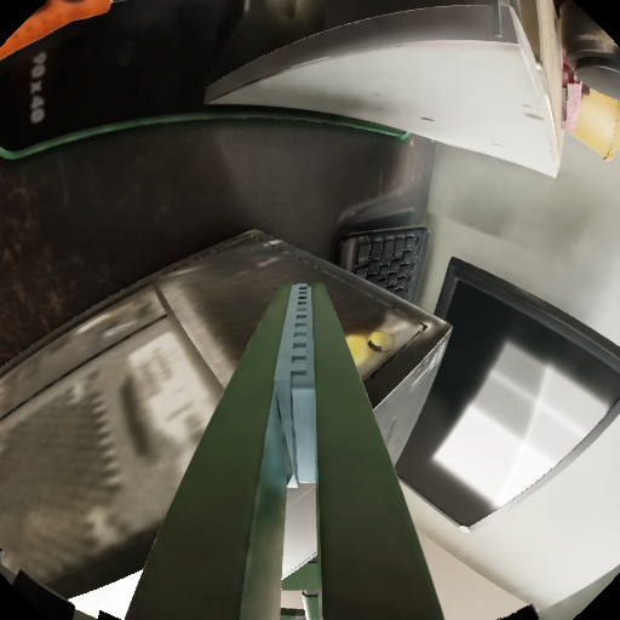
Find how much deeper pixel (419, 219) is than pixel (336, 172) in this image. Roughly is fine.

Roughly 15 cm

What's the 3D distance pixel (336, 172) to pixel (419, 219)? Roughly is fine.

Roughly 20 cm

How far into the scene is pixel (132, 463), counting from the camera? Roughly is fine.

Roughly 8 cm

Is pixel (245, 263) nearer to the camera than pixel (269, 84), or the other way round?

Pixel (269, 84)

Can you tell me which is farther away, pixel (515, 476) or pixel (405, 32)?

Pixel (515, 476)

